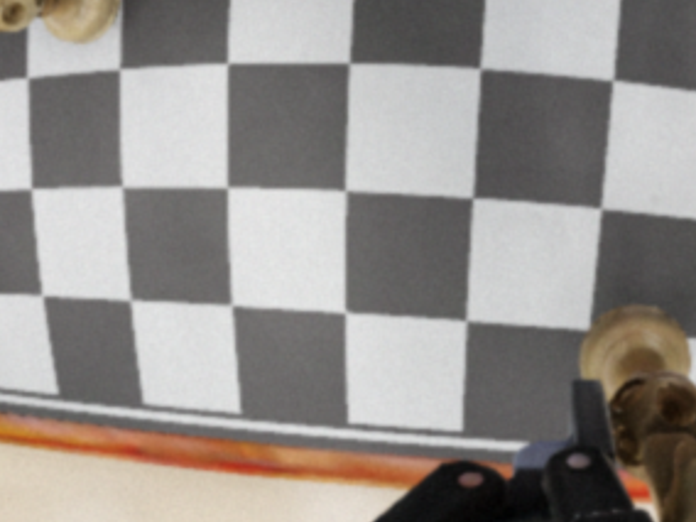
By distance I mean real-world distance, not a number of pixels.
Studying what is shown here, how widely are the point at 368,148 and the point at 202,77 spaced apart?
0.060 m

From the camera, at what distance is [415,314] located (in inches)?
9.09

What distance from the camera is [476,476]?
0.362ft

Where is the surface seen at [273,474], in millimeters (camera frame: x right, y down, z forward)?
(-30, 79, 265)

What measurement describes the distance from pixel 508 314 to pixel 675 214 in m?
0.062

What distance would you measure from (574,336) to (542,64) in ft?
0.284

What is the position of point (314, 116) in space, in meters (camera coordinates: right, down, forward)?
(-0.011, -0.045, 0.222)

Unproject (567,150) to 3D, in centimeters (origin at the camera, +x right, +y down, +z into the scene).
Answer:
(6.5, -3.4, 20.8)

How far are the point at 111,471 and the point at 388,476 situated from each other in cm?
13.0

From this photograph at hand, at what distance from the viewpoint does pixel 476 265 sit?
0.223m

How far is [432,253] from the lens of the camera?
0.225 meters

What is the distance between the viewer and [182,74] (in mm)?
228

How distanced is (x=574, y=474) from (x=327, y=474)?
0.525 ft

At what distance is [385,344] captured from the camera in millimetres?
235

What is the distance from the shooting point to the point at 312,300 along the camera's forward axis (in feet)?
0.777

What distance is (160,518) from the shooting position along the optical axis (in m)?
0.300

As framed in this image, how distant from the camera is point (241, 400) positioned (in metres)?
0.252
